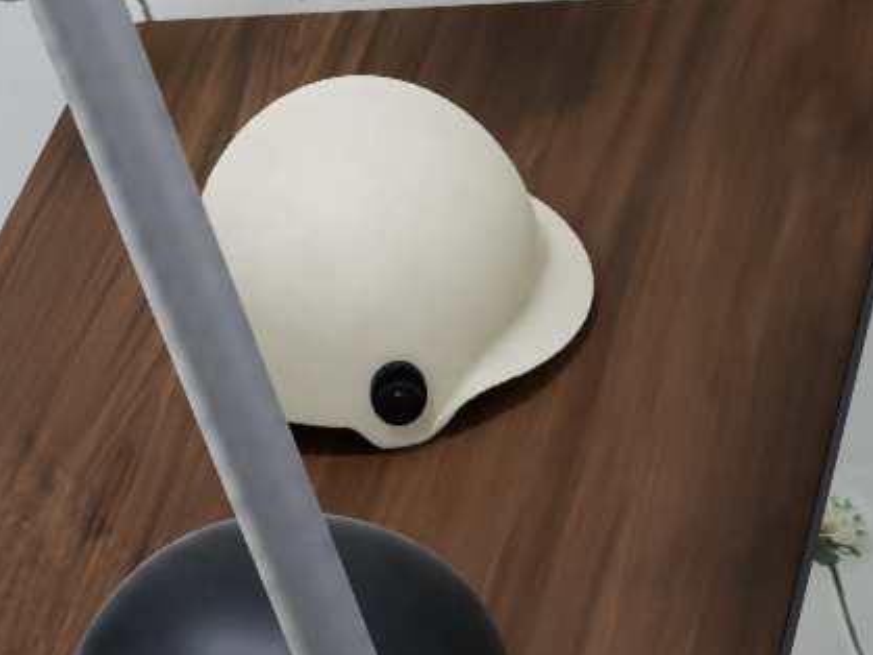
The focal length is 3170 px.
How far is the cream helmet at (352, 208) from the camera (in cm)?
183.4
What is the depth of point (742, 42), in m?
2.011
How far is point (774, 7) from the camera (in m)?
2.028
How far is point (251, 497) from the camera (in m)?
0.955
